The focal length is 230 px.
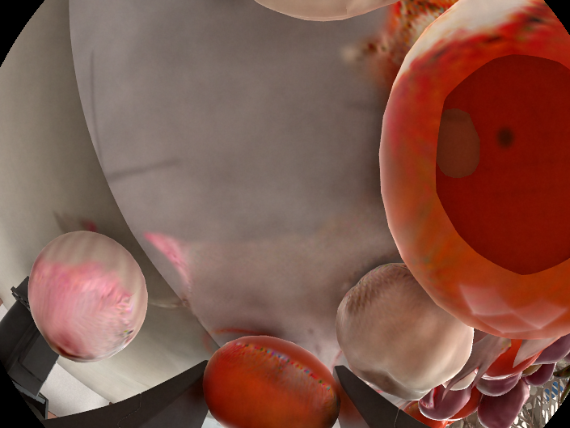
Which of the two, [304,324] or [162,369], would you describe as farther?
[162,369]

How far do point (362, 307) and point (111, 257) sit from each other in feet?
0.206

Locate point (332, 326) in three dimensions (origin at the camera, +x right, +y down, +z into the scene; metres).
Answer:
(0.018, 0.042, 0.077)

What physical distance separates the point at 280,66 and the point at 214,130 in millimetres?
20

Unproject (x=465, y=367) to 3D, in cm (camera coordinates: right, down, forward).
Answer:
(5.5, 4.8, 4.2)

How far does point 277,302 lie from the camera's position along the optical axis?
0.072m

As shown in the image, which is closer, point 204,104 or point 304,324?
point 204,104

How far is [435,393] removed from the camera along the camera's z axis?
8.6 centimetres

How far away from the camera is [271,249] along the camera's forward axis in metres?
0.061

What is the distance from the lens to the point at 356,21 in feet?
0.106

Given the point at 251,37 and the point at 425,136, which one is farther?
the point at 251,37

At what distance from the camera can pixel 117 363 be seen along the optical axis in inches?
6.05

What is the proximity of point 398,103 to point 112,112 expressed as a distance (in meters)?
0.064

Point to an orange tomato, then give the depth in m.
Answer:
(288, 403), 0.046 m

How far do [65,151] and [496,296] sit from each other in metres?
0.107

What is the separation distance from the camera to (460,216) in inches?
1.73

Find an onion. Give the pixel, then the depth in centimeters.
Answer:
[80, 301], 3.3 centimeters

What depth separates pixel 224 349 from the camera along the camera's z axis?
0.211 feet

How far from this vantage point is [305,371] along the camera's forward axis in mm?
55
